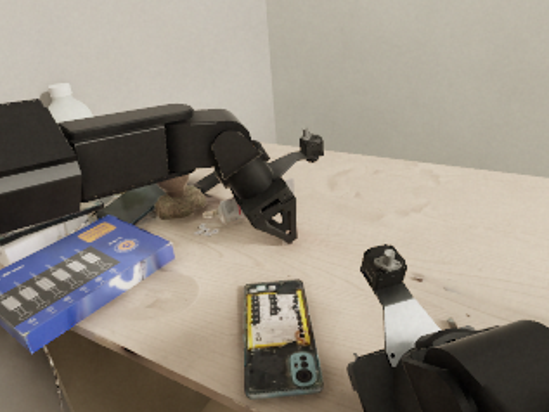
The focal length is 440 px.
The actual distance between the opened smartphone located at 276,340 and the blue screwdriver set box located at 49,286 is close to 295 millimetres.
From the viewpoint of this photo, the blue screwdriver set box located at 49,286 is 543 millimetres away.
In camera coordinates, the spot at 99,307 has a depth of 539 millimetres.
